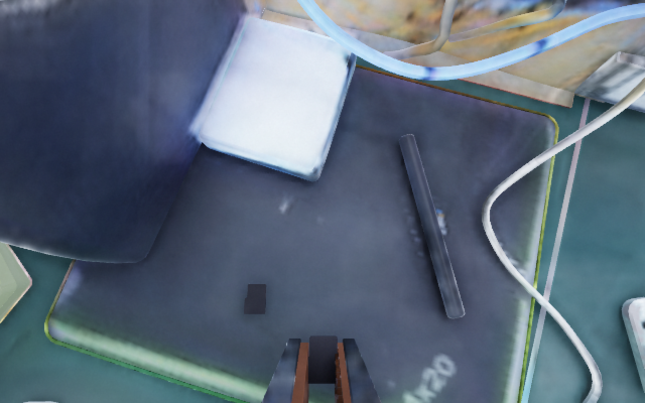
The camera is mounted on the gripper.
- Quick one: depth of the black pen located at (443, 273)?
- 16.3cm
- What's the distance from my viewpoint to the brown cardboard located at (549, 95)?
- 19.3cm
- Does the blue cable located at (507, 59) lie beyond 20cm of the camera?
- No
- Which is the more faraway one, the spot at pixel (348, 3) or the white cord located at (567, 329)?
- The spot at pixel (348, 3)
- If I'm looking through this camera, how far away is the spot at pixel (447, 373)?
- 16.2cm
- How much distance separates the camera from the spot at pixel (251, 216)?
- 17.8cm
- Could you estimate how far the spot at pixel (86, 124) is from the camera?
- 11.0cm
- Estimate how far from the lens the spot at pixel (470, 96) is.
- 19.2cm
